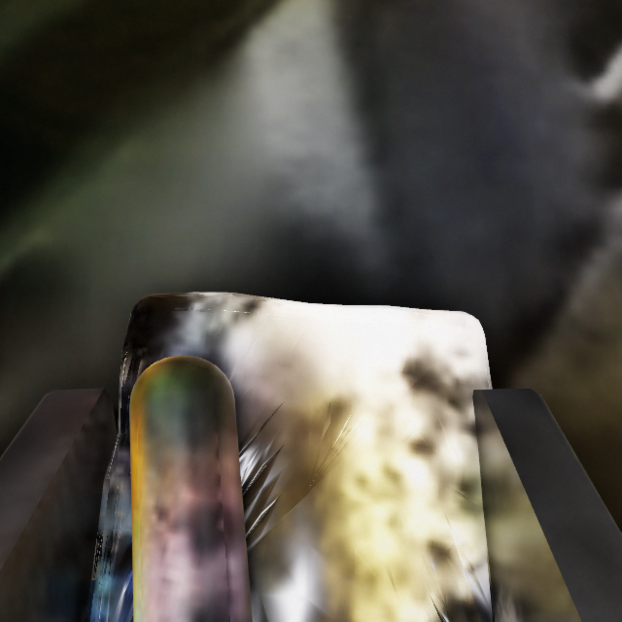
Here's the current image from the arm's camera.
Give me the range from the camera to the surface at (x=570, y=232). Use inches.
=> Close to 3.7 in.
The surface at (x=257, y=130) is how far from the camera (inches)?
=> 3.9 in.
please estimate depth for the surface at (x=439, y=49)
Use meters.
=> Around 0.105 m.
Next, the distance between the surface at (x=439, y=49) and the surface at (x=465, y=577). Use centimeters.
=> Straight line: 8.2 cm.
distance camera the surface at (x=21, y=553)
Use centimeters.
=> It's about 5.0 cm away.
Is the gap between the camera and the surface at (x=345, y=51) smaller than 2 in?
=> No
